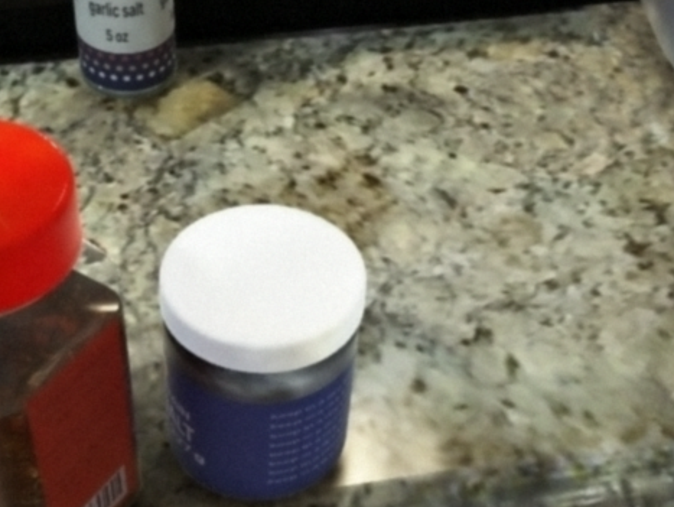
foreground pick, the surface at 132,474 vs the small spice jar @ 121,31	The surface at 132,474
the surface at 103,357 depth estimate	36.3 centimeters
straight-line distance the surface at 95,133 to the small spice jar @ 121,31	4.7 centimeters
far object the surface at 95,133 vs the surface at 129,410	The surface at 95,133
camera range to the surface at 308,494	43.6 centimeters
